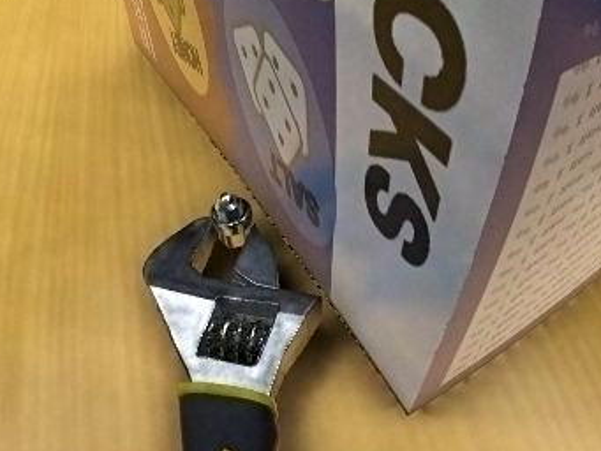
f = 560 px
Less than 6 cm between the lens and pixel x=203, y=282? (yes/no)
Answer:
no
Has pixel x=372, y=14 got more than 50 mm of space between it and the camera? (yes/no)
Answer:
yes
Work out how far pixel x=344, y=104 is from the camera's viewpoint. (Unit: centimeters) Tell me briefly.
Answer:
The camera sees pixel x=344, y=104 at a depth of 11.0 cm.
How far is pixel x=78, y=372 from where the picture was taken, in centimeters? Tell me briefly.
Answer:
In this image, the depth of pixel x=78, y=372 is roughly 15.5 cm.
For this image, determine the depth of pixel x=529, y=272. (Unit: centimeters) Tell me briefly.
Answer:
Pixel x=529, y=272 lies at roughly 11.7 cm from the camera.
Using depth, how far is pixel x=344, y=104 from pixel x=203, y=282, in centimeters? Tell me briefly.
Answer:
The distance of pixel x=344, y=104 from pixel x=203, y=282 is about 7.4 cm.
